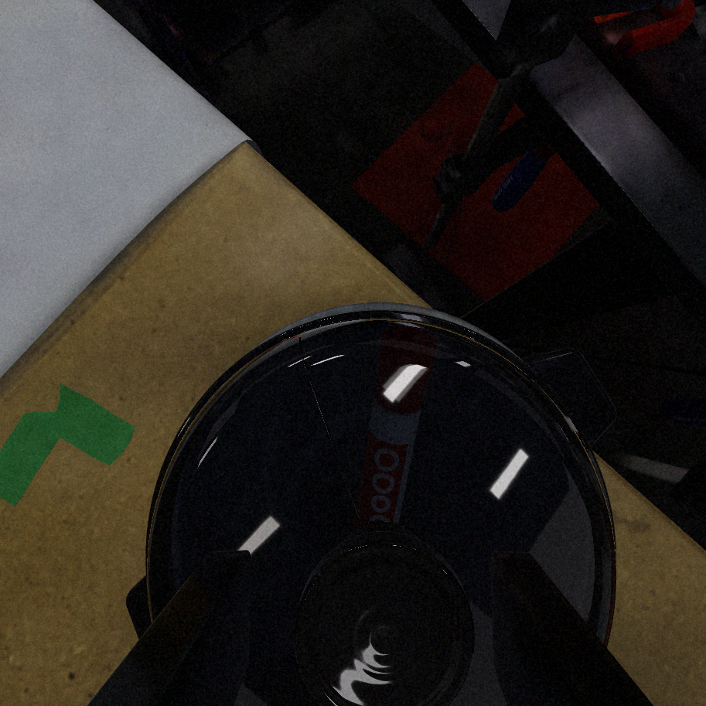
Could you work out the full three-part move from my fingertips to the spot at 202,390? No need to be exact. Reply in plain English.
Move the gripper 3 inches to the left, 1 inch up and 4 inches forward.

